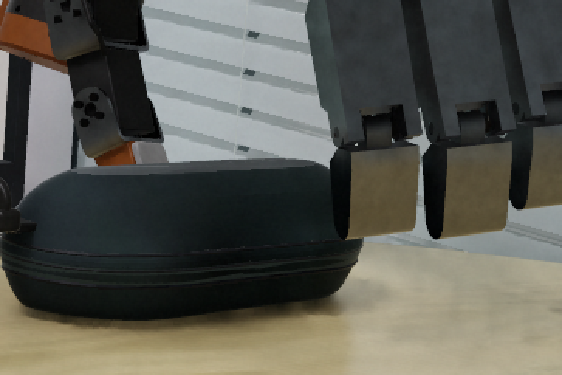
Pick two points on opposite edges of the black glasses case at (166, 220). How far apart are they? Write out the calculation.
True size ≈ 6.5 cm
Edge pixels: (164, 163), (172, 318)
Size in the image = √((172 − 164)² + (318 − 163)²) = 155 px
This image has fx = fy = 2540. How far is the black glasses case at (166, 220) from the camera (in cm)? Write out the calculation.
Distance = focal length × true size ÷ size in the image = 2540 × 6.5 ÷ 155 = 106.5 cm
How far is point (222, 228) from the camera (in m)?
1.013
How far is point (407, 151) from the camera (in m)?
0.982
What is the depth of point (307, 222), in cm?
104.1
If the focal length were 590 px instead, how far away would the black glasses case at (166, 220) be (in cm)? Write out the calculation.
Distance = focal length × true size ÷ size in the image = 590 × 6.5 ÷ 155 = 24.7 cm
